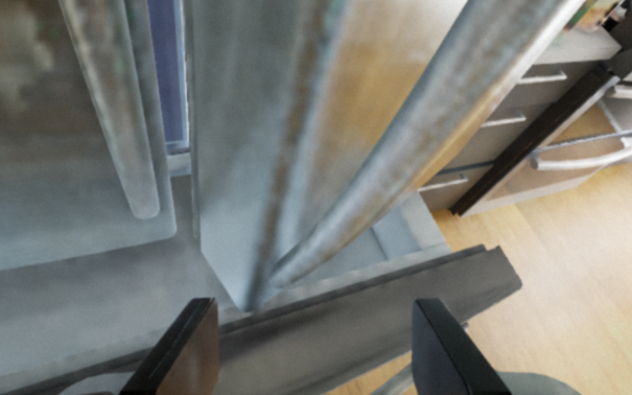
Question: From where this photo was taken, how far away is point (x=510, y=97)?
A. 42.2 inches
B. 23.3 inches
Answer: A.

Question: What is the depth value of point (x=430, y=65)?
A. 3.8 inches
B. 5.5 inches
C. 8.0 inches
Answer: B.

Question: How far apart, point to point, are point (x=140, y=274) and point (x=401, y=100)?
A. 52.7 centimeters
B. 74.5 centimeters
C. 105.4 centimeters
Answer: A.

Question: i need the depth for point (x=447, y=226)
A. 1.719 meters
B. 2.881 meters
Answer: A.

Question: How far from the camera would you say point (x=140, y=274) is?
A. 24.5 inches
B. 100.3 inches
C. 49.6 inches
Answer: A.

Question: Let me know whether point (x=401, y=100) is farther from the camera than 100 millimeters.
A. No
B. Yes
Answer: B.

